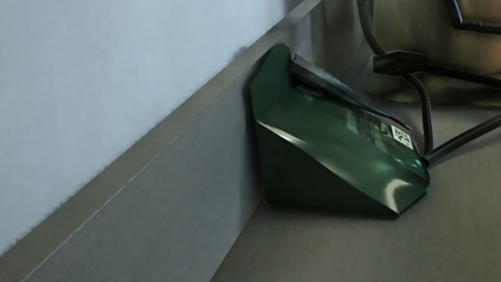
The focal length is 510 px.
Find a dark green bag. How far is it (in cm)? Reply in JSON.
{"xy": [308, 168], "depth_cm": 33.3}
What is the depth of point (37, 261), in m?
0.18
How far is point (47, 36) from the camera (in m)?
0.20
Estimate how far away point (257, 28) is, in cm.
39.5
